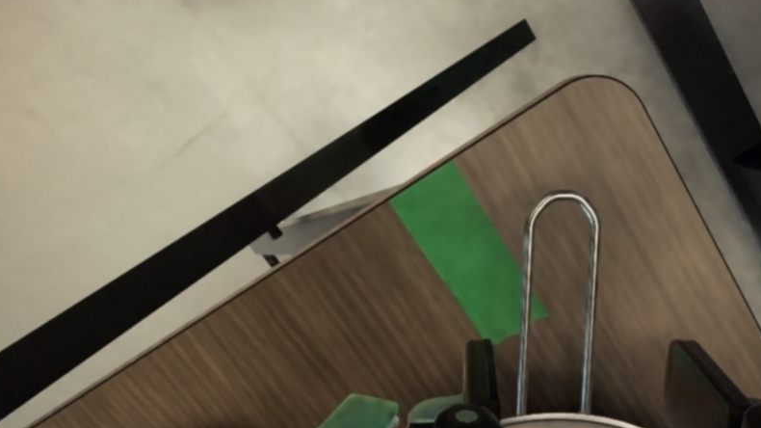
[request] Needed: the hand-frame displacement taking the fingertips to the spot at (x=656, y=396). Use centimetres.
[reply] 3.7 cm right, 3.2 cm down, 4.4 cm forward
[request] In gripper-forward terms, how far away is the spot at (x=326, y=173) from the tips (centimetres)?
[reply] 38.5 cm
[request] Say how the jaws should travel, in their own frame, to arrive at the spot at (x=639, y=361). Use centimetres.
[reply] 3.0 cm right, 1.9 cm down, 4.4 cm forward
